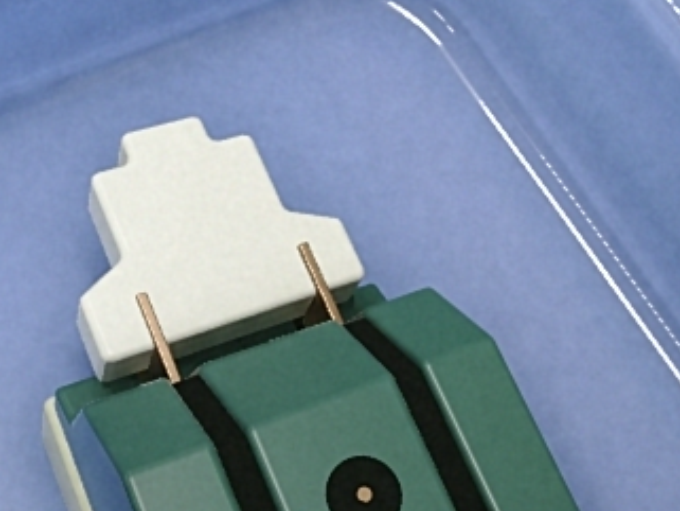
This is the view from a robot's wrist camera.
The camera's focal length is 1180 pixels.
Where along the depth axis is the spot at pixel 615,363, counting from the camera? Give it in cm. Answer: about 17.5 centimeters
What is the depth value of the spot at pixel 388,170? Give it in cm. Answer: about 18.0 centimeters
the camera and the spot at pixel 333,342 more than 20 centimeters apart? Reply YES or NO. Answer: NO
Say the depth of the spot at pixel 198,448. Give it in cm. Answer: about 11.1 centimeters
